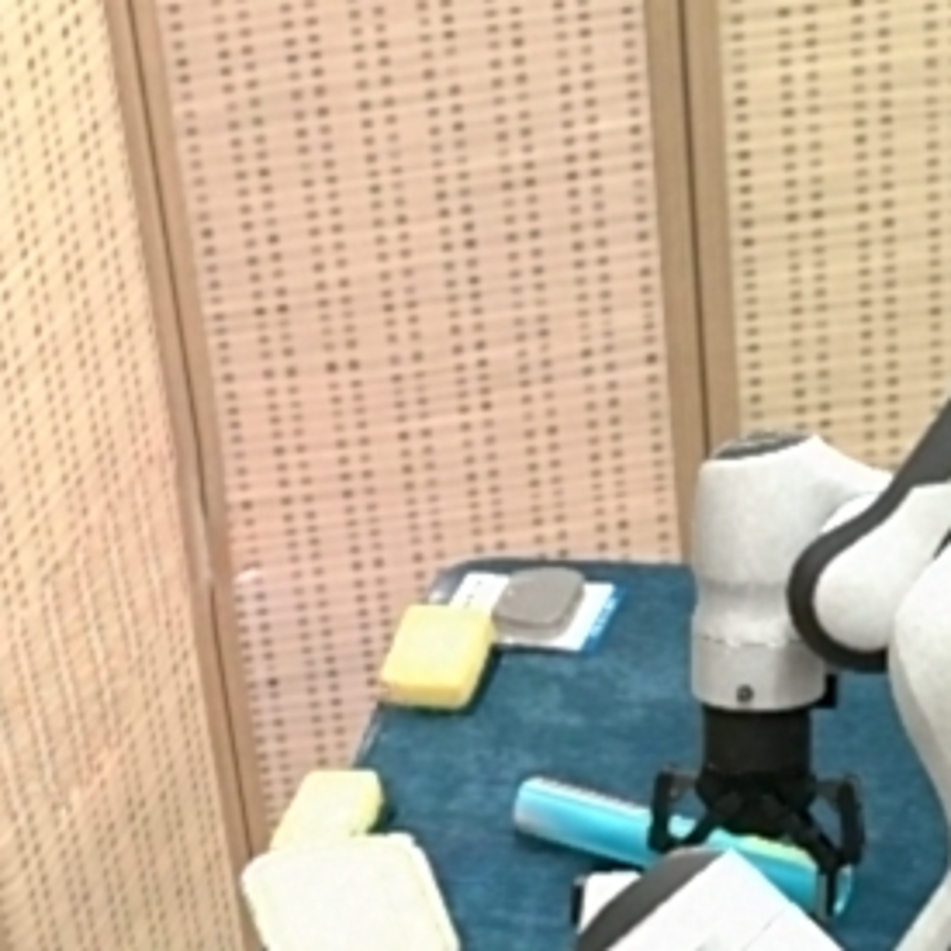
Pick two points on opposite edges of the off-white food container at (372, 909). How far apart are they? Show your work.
Actual span: about 14.0 cm
Edge pixels: (256, 929), (438, 899)
Apparent span = sqrt((438 - 256)^2 + (929 - 899)^2) = 184 px
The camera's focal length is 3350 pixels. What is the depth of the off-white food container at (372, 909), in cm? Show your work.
Distance = focal length * actual span / apparent span = 3350 * 14.0 / 184 = 254.9 cm
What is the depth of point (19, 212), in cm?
288.6
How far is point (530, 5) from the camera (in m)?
3.000
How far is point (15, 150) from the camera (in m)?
2.866
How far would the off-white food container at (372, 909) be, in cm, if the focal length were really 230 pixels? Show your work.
Distance = focal length * actual span / apparent span = 230 * 14.0 / 184 = 17.5 cm
